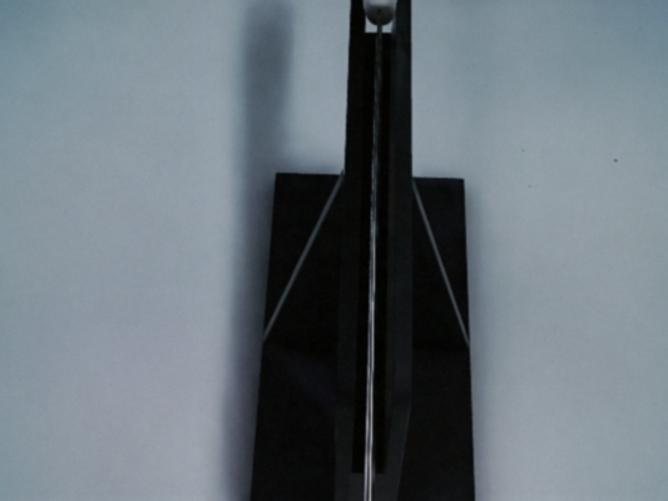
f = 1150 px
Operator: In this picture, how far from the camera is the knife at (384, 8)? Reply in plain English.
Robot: Depth: 34.7 cm.
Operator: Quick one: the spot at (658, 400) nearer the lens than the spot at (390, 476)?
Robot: No
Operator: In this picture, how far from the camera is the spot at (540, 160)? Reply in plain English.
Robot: Approximately 49.1 cm.
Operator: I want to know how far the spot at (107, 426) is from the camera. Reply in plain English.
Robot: About 42.2 cm.
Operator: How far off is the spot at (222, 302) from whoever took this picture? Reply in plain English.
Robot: 45.1 cm from the camera.
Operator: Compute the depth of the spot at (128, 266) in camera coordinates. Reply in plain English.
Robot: Depth: 46.0 cm.
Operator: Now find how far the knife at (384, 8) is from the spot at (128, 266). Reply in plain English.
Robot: About 16.9 cm.
